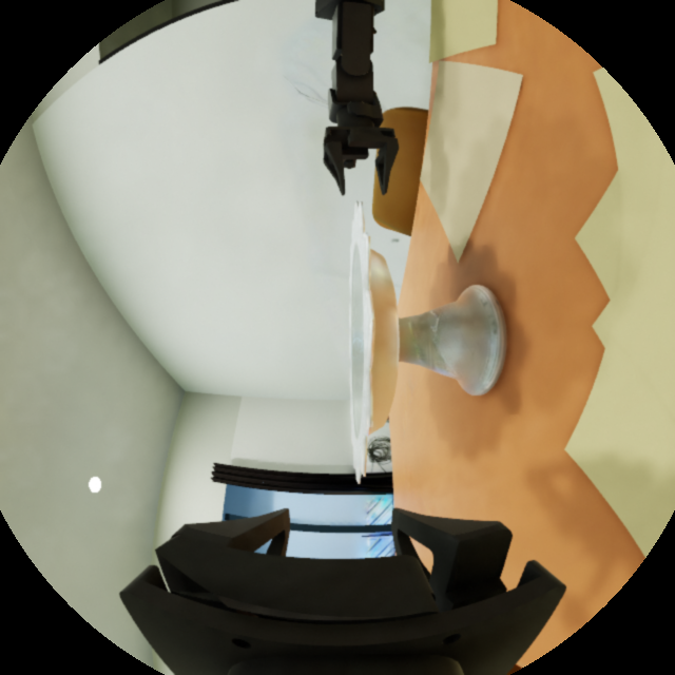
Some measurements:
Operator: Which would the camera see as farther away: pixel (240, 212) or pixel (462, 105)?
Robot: pixel (240, 212)
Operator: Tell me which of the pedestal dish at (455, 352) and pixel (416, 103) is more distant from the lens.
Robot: pixel (416, 103)
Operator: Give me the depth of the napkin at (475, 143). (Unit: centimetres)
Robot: 24.1 centimeters
